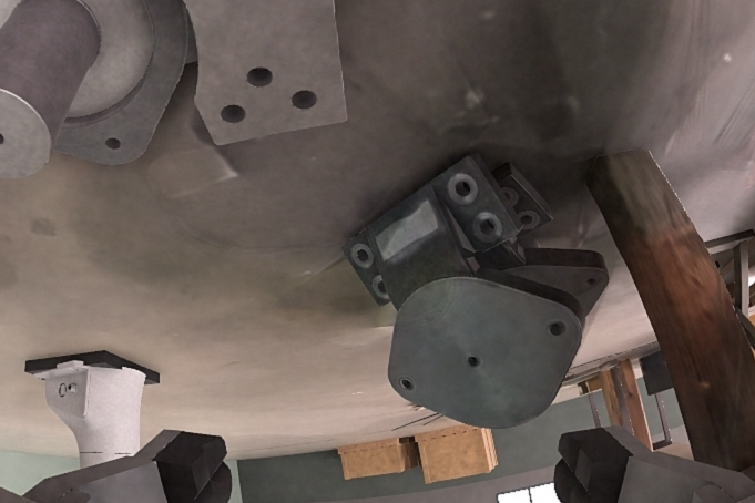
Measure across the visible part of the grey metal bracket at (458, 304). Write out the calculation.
Physical span ≈ 19.5 cm
Edge pixels: (393, 208), (535, 417)
Apparent span = √((535 - 393)² + (417 - 208)²) = 253 px
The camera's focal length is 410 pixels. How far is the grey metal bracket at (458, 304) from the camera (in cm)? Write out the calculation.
Distance from the camera = focal length × physical span / apparent span = 410 × 19.5 / 253 = 31.6 cm
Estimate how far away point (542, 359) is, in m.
0.275
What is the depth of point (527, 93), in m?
0.233
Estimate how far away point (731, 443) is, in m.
0.193
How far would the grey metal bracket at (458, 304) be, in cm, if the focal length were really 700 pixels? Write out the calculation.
Distance from the camera = focal length × physical span / apparent span = 700 × 19.5 / 253 = 54.0 cm
